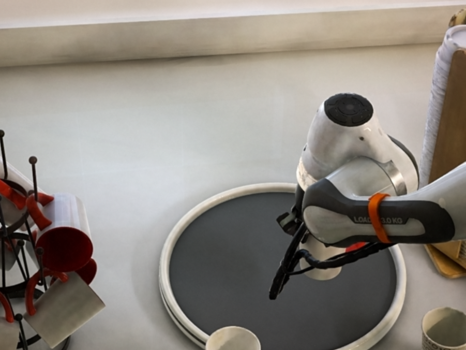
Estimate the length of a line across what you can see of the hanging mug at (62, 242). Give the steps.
Real size ≈ 13.2 cm
Opposite edges: (53, 194), (68, 272)
Size in the image = √((68 - 53)² + (272 - 194)²) = 79 px
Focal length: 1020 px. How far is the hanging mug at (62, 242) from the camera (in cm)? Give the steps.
Depth = focal length × real size / size in the image = 1020 × 13.2 / 79 = 170.4 cm
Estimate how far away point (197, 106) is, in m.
2.29
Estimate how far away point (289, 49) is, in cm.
246.2
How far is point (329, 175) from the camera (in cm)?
141.8
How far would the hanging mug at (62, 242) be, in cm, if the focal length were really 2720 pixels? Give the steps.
Depth = focal length × real size / size in the image = 2720 × 13.2 / 79 = 454.5 cm
